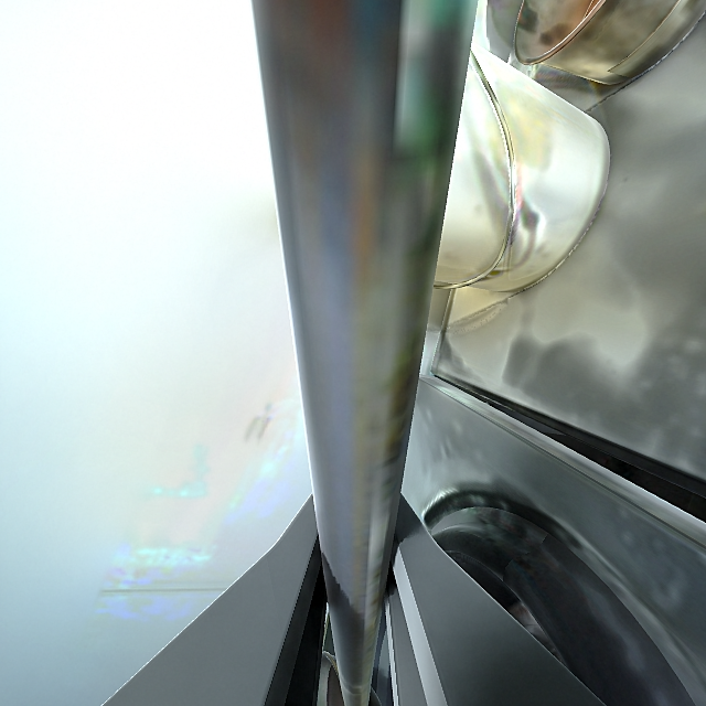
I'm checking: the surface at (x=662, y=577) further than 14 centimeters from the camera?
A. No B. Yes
B. Yes
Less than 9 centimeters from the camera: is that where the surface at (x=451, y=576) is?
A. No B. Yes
B. Yes
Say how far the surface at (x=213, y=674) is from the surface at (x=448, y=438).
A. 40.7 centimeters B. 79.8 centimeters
A. 40.7 centimeters
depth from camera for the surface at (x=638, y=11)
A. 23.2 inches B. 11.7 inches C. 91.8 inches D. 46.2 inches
B. 11.7 inches
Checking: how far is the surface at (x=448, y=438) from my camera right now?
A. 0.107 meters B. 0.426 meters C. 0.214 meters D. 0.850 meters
B. 0.426 meters
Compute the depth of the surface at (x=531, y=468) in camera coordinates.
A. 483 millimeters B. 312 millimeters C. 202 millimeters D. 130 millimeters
B. 312 millimeters
